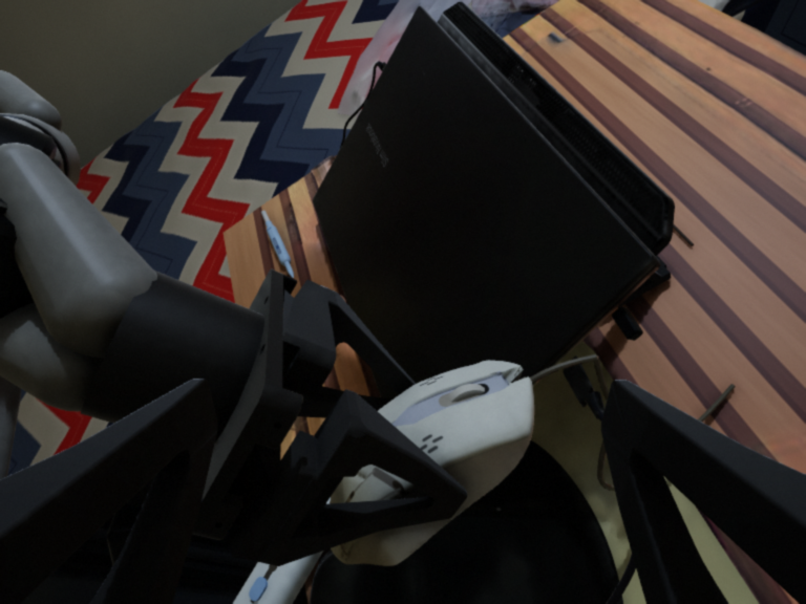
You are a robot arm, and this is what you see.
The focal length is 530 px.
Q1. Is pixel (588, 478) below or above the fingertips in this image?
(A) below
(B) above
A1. A

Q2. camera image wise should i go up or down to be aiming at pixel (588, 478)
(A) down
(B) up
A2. A

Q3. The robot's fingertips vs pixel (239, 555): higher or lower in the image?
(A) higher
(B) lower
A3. A

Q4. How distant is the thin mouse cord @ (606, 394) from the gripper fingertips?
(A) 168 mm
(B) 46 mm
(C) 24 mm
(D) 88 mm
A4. A

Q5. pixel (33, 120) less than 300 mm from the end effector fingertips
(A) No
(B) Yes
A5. A

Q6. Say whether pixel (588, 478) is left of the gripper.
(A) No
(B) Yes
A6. A

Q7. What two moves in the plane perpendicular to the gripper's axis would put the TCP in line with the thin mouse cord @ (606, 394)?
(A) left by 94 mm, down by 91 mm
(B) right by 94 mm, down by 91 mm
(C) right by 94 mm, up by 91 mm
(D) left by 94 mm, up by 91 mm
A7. B

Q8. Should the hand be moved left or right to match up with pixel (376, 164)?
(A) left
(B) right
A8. A

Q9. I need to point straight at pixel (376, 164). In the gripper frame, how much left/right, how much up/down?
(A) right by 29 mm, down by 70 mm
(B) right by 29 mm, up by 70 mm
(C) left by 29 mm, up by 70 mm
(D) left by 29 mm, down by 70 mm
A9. D

